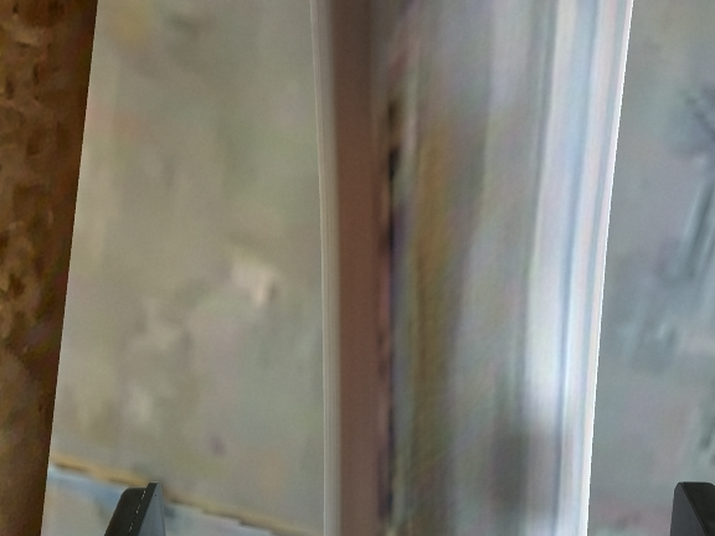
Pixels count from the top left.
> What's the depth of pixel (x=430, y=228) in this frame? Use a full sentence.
In camera coordinates, pixel (x=430, y=228) has a depth of 0.163 m.
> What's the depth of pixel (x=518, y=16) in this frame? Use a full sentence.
In camera coordinates, pixel (x=518, y=16) has a depth of 0.151 m.
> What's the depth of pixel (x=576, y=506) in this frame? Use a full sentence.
In camera coordinates, pixel (x=576, y=506) has a depth of 0.190 m.
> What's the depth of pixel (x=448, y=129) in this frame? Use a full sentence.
In camera coordinates, pixel (x=448, y=129) has a depth of 0.157 m.
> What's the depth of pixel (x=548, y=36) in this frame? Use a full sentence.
In camera coordinates, pixel (x=548, y=36) has a depth of 0.153 m.
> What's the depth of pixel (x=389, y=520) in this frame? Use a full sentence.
In camera coordinates, pixel (x=389, y=520) has a depth of 0.183 m.
